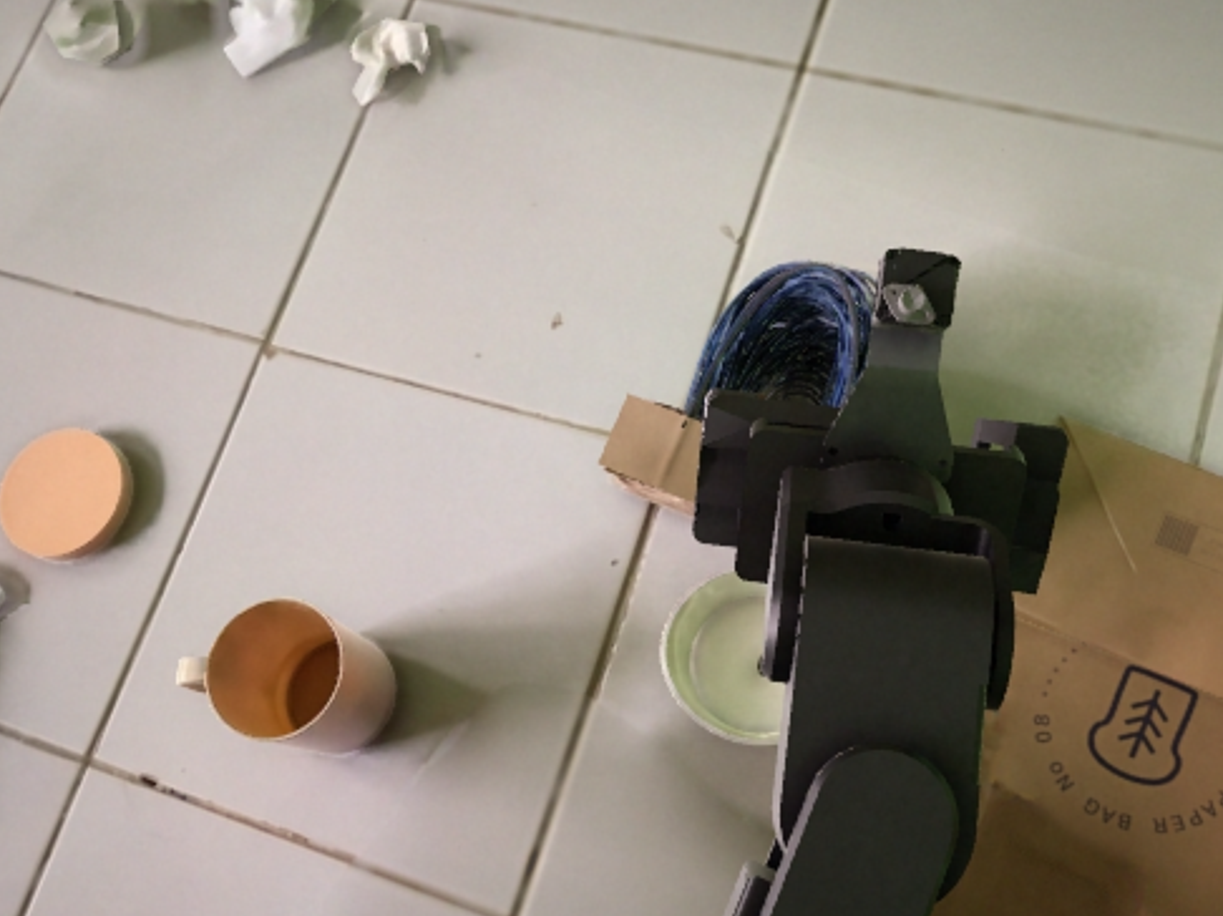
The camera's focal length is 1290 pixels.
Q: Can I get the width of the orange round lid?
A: That'd be about 9.4 cm.
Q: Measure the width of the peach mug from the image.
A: About 8.2 cm.
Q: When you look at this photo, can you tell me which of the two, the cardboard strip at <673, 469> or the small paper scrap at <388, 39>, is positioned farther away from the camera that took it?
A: The small paper scrap is deeper.
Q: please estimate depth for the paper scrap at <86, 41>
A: It's about 101.9 cm away.
